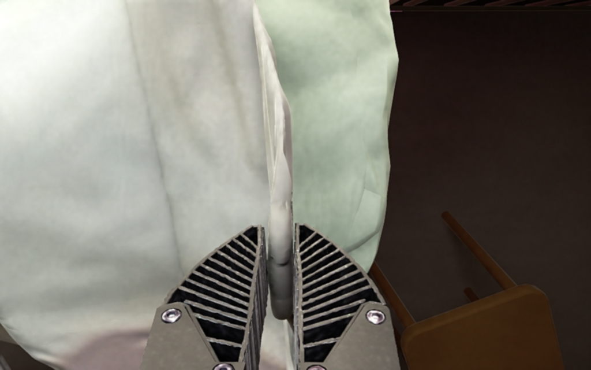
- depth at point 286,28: 305 mm
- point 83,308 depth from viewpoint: 339 mm
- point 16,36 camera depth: 285 mm
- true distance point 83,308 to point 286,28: 250 mm
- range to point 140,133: 307 mm
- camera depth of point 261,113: 252 mm
